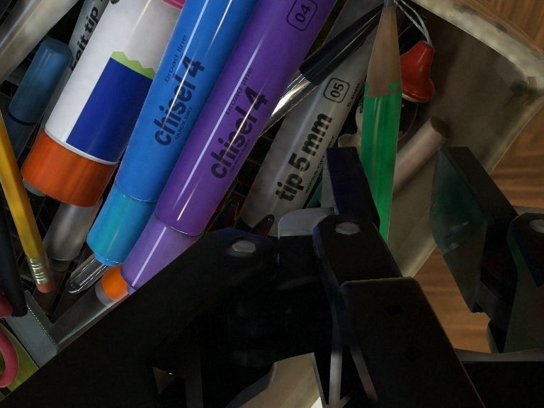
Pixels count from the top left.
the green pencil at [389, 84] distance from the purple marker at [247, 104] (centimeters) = 5
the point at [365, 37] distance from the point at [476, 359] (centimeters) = 12
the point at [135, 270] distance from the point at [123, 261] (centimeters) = 1
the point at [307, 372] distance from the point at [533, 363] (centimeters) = 13
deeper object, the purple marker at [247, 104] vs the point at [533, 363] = purple marker at [247, 104]
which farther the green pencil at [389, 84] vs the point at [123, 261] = point at [123, 261]
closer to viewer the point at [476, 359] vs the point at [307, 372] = point at [476, 359]
